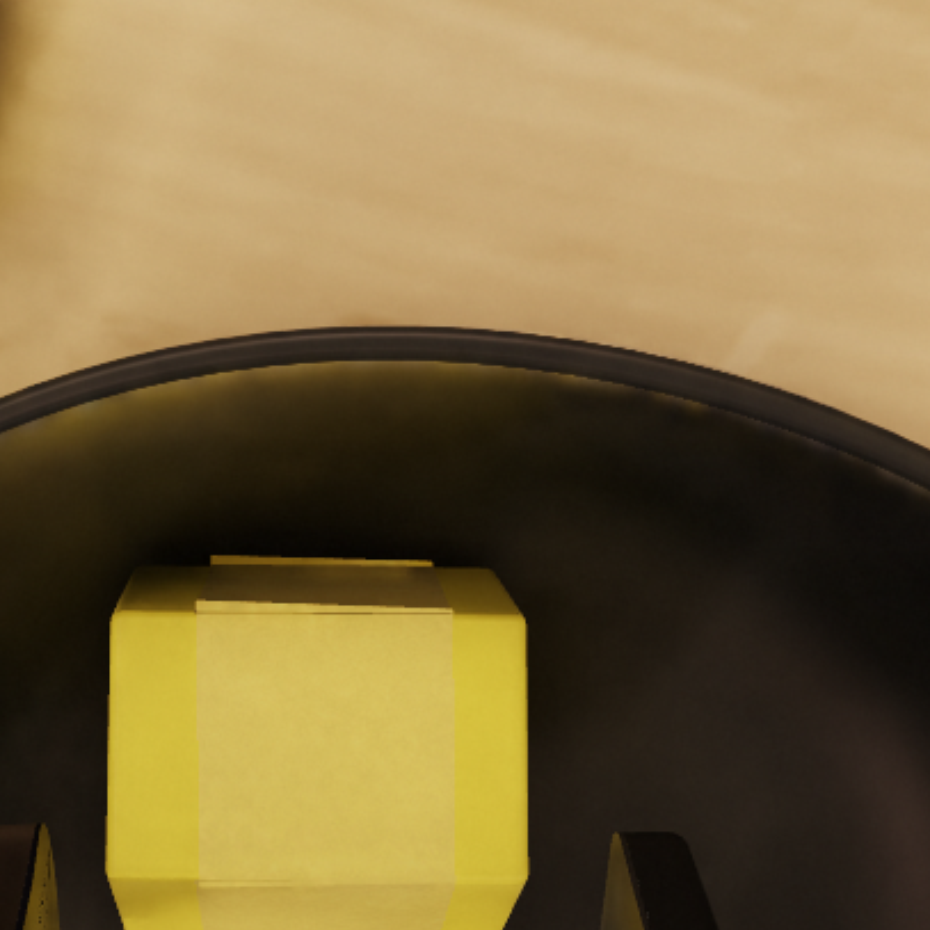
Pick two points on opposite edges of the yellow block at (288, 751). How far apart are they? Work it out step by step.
True size ≈ 3.9 cm
Endpoints: (107, 751), (527, 751)
Size in pixels = 527 - 107 = 420 px
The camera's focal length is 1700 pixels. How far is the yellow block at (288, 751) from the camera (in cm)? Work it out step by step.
Distance = focal length · true size / size in pixels = 1700 · 3.9 / 420 = 15.8 cm
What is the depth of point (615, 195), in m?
0.177
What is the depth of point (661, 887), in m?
0.153
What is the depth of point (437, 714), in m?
0.160
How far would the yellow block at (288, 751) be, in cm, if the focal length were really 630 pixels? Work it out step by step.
Distance = focal length · true size / size in pixels = 630 · 3.9 / 420 = 5.8 cm
